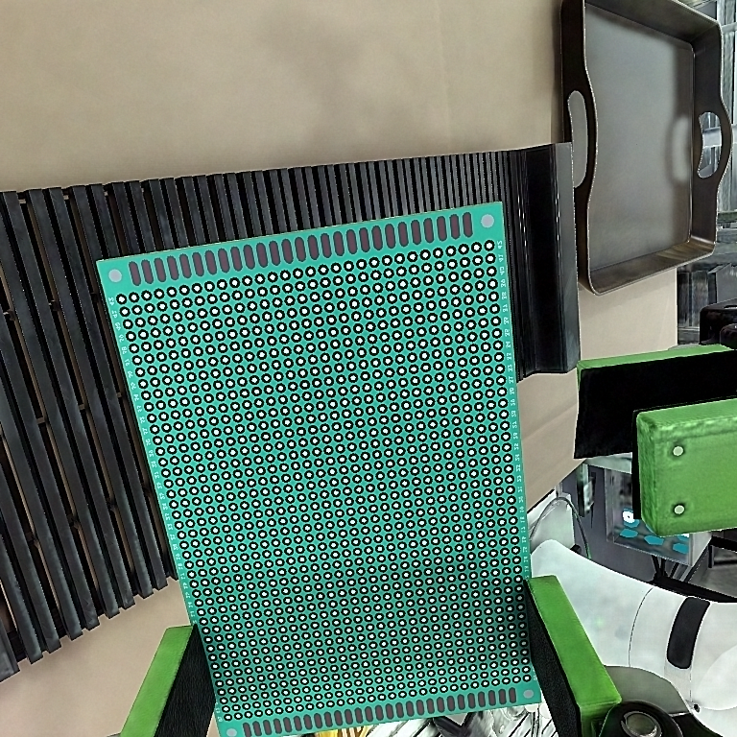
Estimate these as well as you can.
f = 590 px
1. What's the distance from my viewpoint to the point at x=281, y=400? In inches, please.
4.9 in
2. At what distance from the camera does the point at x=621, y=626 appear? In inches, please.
27.0 in
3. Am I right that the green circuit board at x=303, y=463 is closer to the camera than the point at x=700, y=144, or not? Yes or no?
yes
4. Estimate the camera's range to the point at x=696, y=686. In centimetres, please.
63.0 cm
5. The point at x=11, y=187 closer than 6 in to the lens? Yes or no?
no
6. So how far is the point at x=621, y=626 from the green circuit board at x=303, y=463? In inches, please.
27.3 in
